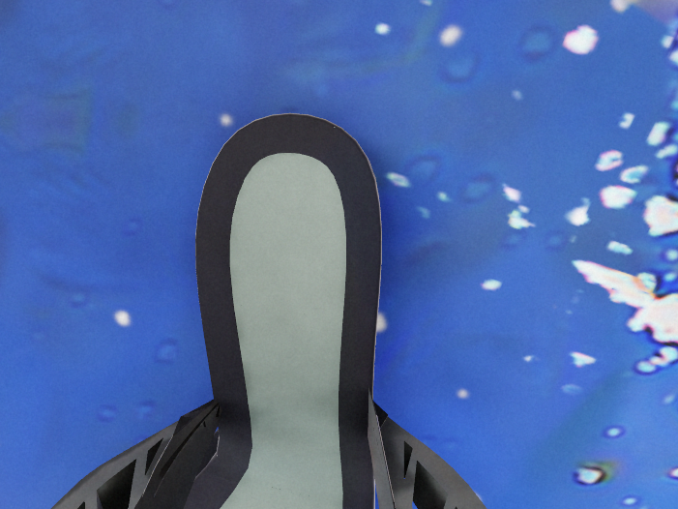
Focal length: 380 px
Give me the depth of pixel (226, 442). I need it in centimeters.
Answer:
About 13 cm
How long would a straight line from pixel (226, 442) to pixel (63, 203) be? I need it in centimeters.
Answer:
About 12 cm
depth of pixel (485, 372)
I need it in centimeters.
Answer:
About 16 cm
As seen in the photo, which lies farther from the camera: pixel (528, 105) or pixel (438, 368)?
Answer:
Pixel (438, 368)
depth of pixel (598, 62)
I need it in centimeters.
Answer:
About 13 cm
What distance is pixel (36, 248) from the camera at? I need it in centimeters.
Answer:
About 17 cm
